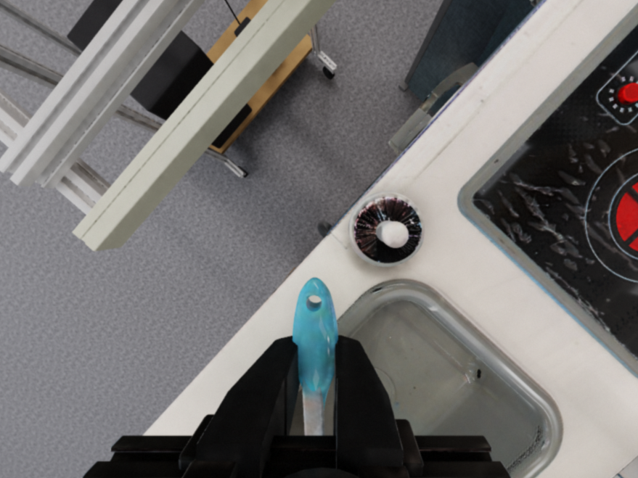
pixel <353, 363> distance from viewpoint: 8.0 cm.
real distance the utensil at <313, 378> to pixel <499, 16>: 63.6 cm.
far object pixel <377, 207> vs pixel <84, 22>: Pixel <84, 22>.
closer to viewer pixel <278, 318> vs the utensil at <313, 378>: The utensil at <313, 378>.
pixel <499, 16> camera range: 36.1 cm.
